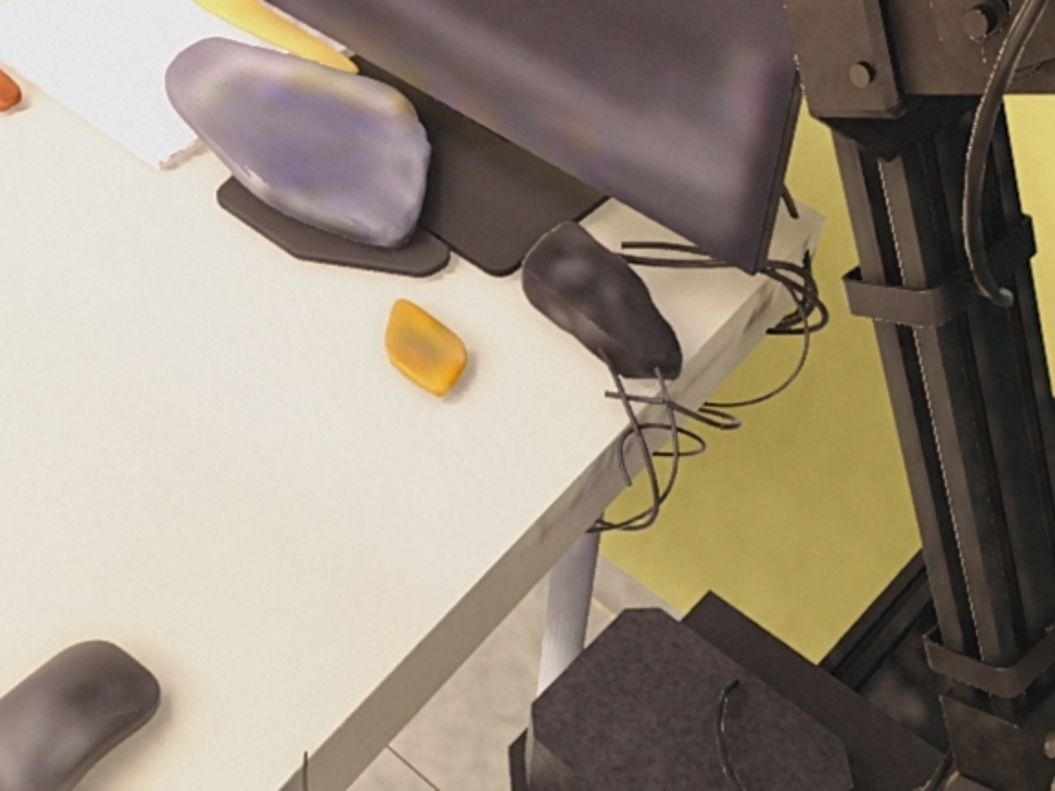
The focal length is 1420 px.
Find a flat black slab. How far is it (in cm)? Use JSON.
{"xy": [403, 259], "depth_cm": 87.2}
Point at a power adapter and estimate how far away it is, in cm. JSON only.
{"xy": [599, 301], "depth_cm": 82.0}
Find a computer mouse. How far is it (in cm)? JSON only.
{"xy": [61, 693], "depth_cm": 64.3}
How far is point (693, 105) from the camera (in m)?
0.750
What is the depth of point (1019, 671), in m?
0.384
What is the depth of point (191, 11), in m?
1.038
